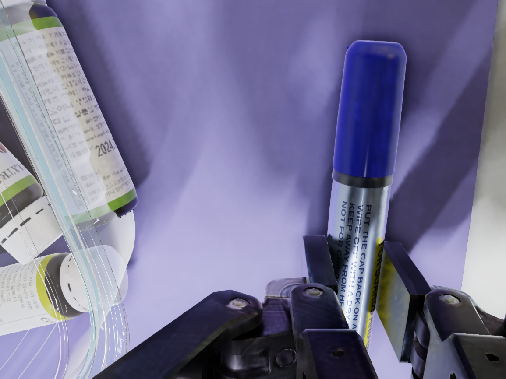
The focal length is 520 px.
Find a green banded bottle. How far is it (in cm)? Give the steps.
Position in the image: (76, 82)
Opposite edges: (41, 3), (128, 212)
Apparent span = sqrt((128 - 41)**2 + (212 - 3)**2) = 226 px
Physical span ~ 6.3 cm
Distance from the camera = focal length * physical span / apparent span = 520 * 6.3 / 226 = 14.5 cm
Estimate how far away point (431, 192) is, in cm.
16.8
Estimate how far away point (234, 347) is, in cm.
11.7
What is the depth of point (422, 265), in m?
0.178
